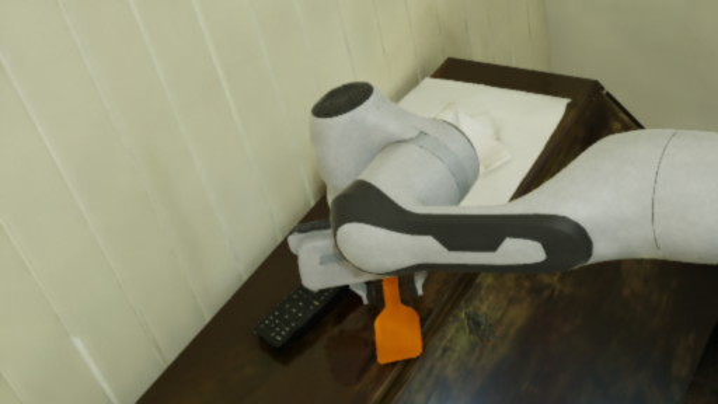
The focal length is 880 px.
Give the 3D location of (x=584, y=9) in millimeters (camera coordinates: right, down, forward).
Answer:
(469, -402, 1838)

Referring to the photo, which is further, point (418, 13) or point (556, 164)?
point (418, 13)

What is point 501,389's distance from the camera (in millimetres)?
1057

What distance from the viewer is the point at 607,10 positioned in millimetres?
1806

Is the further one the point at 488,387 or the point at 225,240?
the point at 225,240

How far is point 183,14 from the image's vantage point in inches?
40.11

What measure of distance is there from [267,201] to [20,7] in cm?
46.9

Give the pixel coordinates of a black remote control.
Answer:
(276,323)

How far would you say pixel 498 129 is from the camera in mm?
1315

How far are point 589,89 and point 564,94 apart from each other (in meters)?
0.040

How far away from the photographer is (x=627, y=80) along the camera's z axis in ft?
6.203

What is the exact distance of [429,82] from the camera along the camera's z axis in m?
1.460

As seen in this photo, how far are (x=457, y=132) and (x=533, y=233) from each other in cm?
18.3

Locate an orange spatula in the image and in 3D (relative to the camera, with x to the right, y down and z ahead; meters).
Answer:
(390, 340), at (0.037, 0.163, 1.038)

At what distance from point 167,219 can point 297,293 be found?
18.6 cm

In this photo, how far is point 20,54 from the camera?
33.56 inches

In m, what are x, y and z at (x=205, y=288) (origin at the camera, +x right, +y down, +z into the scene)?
(-0.201, 0.113, 1.153)

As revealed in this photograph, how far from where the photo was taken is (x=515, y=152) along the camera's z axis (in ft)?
4.183

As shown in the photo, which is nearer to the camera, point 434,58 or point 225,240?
point 225,240
